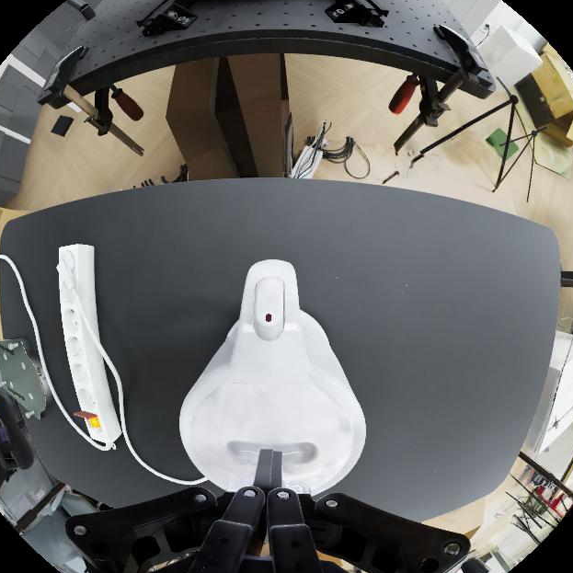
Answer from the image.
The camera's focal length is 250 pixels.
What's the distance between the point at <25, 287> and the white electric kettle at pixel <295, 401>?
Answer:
about 0.560 metres
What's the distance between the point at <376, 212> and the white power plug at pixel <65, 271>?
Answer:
about 0.432 metres
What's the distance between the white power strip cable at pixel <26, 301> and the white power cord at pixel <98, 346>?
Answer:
about 0.279 metres
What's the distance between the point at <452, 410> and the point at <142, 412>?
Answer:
about 0.511 metres
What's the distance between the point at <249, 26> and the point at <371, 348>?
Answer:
about 0.421 metres
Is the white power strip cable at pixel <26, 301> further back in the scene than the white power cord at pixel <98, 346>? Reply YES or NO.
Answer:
YES
